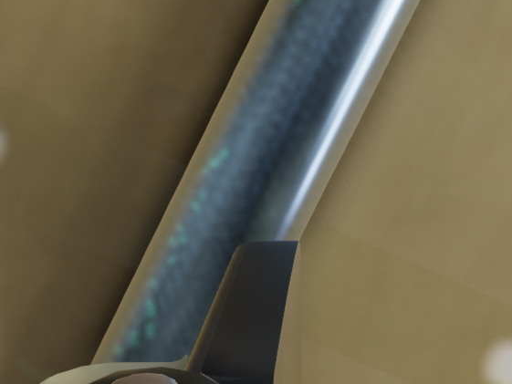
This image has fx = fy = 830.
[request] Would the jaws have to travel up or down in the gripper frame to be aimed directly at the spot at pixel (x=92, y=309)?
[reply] down
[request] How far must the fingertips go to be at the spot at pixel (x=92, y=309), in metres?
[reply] 0.075
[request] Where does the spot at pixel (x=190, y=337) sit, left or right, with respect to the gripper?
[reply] left
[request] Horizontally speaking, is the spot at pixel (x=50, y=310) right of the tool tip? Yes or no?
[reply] no
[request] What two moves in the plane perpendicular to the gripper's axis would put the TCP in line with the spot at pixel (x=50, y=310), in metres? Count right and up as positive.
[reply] [-0.063, -0.017]
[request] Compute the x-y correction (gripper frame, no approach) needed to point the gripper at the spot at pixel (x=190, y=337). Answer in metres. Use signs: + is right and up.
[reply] [-0.034, -0.012]
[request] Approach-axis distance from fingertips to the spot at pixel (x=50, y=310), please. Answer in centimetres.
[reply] 4.8
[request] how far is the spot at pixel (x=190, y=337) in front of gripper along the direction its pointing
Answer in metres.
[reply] 0.025
